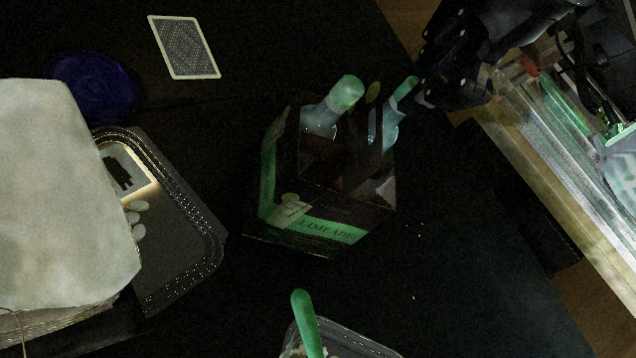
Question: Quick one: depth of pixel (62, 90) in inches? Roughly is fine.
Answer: about 20 inches

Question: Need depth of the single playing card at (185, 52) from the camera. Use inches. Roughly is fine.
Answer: about 29 inches

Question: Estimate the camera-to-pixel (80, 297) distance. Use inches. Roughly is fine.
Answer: about 18 inches

